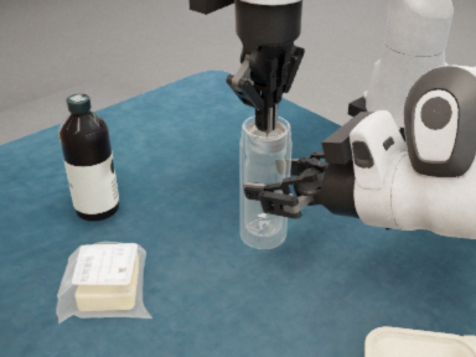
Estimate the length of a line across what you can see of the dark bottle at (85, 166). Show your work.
Real span ≈ 6.4 cm
Edge pixels: (65, 170), (113, 162)
Apparent span = sqrt((113 - 65)^2 + (170 - 162)^2) = 49 px
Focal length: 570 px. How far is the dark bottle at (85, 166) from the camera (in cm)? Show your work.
Depth = focal length * real span / apparent span = 570 * 6.4 / 49 = 74.4 cm
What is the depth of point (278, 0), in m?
0.582
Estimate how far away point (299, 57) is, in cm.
70.1
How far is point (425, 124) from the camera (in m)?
0.558
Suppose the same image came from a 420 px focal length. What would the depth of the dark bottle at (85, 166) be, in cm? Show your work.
Depth = focal length * real span / apparent span = 420 * 6.4 / 49 = 54.9 cm
